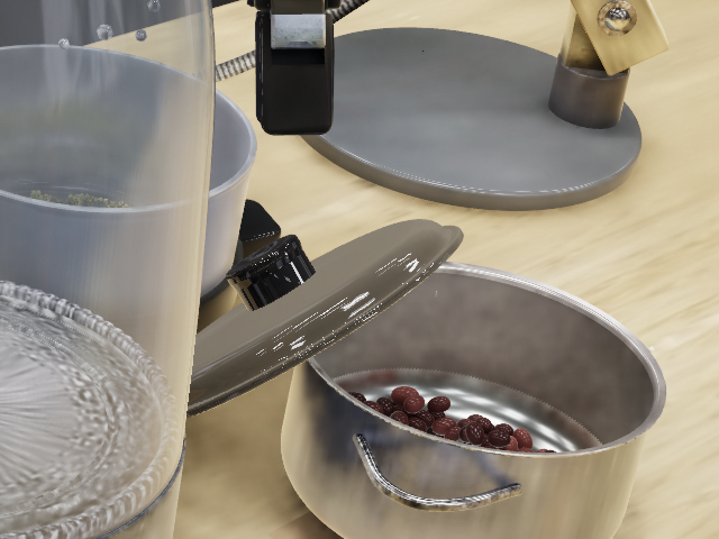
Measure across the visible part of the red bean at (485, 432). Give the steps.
Actual size ≈ 1.7 cm
Edge pixels: (464, 426), (510, 440)
Size in the image = √((510 - 464)² + (440 - 426)²) = 48 px
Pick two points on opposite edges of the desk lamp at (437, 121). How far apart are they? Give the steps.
Actual size ≈ 13.6 cm
Edge pixels: (305, 141), (624, 95)
Size in the image = √((624 - 305)² + (141 - 95)²) = 322 px
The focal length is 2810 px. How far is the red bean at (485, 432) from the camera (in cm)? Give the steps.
Distance = focal length · actual size / size in the image = 2810 · 1.7 / 48 = 99.5 cm
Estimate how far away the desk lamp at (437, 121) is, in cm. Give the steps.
Distance = focal length · actual size / size in the image = 2810 · 13.6 / 322 = 118.7 cm
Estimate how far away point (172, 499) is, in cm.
84.3
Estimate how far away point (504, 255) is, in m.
1.07
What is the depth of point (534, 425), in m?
0.96
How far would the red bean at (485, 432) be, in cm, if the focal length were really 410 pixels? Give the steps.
Distance = focal length · actual size / size in the image = 410 · 1.7 / 48 = 14.5 cm
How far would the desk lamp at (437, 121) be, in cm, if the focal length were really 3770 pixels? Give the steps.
Distance = focal length · actual size / size in the image = 3770 · 13.6 / 322 = 159.2 cm
